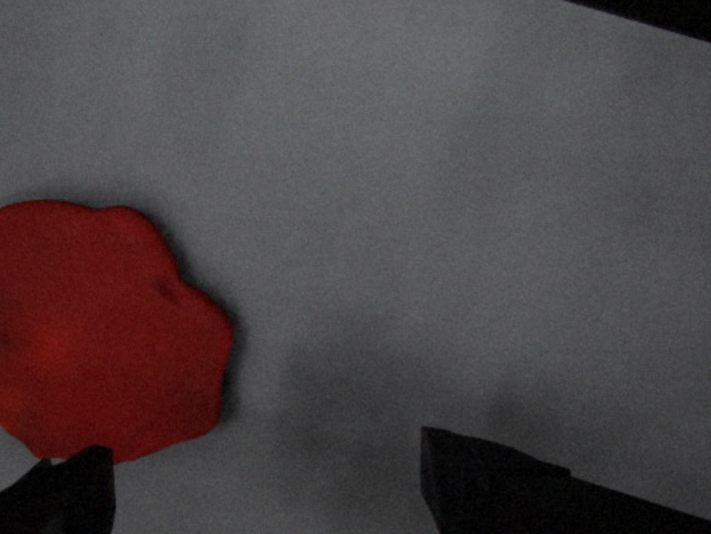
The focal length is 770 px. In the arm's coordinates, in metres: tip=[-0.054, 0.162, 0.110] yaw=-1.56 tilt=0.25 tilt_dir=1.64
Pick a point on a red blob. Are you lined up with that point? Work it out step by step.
Red blob: at (40, 338)
Going straight down, the gripper lands at: (307, 311)
Gap right in the image: about -0.068 m
Gap up in the image: about -0.008 m
Image right, in the arm's axes = (cos(yaw), sin(yaw)) = (cos(-1.56), sin(-1.56)) = (0.011, -1.000)
Image up, in the arm's axes = (-sin(yaw), cos(yaw)) = (1.000, 0.011)
Move = gap right * image right + gap up * image up = -0.068 * (0.011, -1.000) + (-0.008) * (1.000, 0.011) = (-0.009, 0.068) m
Goal = tip + move = (-0.054, 0.162) + (-0.009, 0.068) = (-0.063, 0.230) m
Distance to move = sqrt((-0.009)^2 + 0.068^2) = 0.069 m
Lined up (within 0.02 m)? 0.069 >= 0.02, so no
